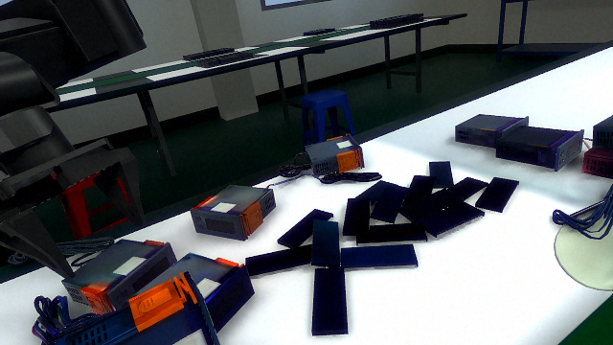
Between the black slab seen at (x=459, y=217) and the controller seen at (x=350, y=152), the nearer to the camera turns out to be the black slab.
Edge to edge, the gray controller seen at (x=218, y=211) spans 9.8 cm.
